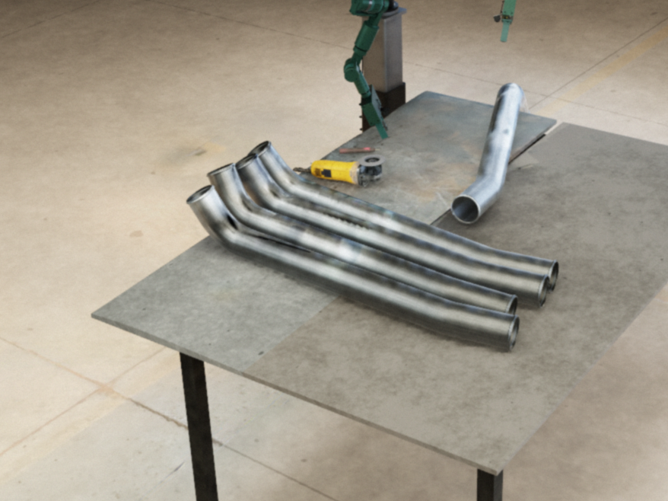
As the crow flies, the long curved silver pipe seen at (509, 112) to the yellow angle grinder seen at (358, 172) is 2.3 ft.
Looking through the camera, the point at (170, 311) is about 12.9 ft away.
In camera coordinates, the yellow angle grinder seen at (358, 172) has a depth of 15.0 ft.
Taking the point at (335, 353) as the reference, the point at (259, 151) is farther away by 2.6 ft.
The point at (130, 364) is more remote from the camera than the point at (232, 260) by 3.9 ft.
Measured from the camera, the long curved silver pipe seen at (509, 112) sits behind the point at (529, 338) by 3.8 ft.
